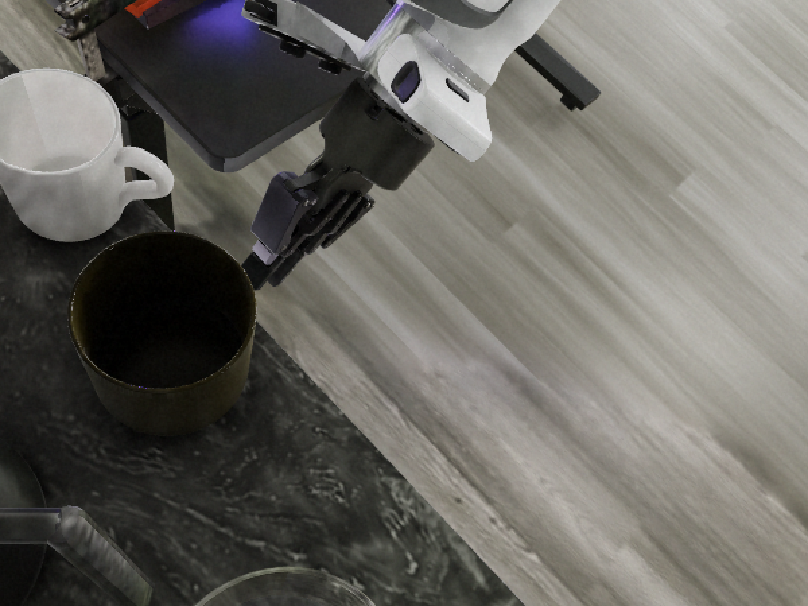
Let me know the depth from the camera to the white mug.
428 mm

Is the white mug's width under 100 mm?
yep

